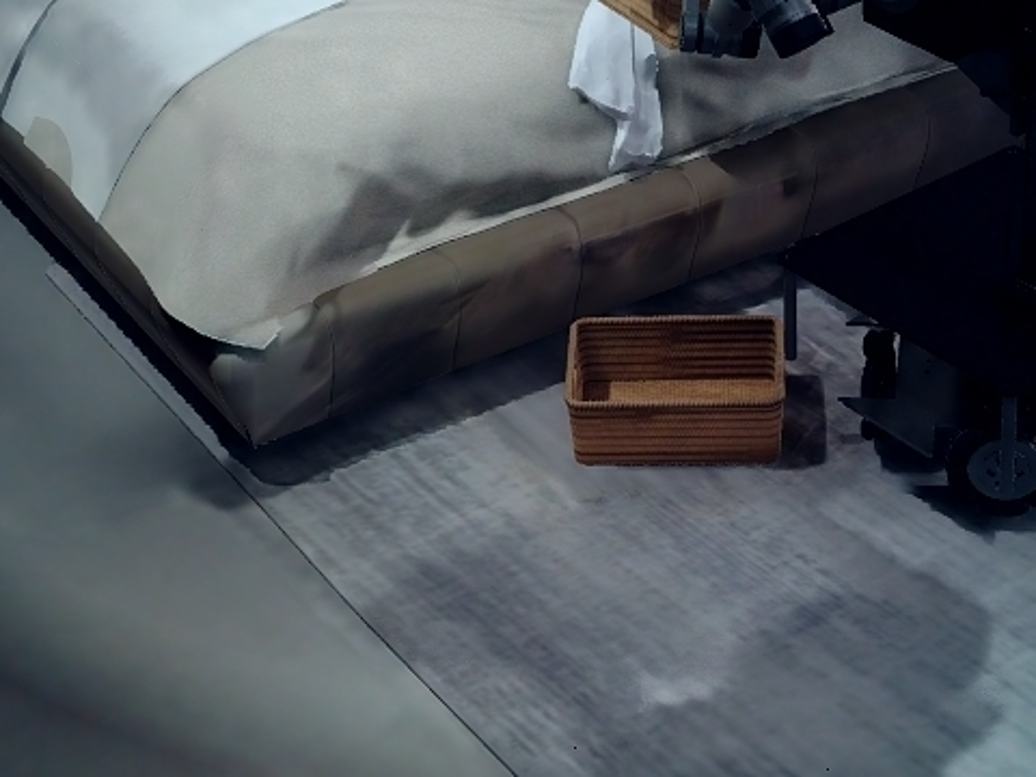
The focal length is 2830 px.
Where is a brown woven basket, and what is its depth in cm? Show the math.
Position in the image: (659, 380)
Edges: (565, 391), (785, 388)
Size in pixels = √((785 - 565)² + (391 - 388)²) = 220 px
Physical size ≈ 34.4 cm
Depth = focal length · physical size / size in pixels = 2830 · 34.4 / 220 = 442.5 cm
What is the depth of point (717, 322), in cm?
454.2
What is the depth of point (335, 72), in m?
4.595
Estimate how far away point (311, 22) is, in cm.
473.9
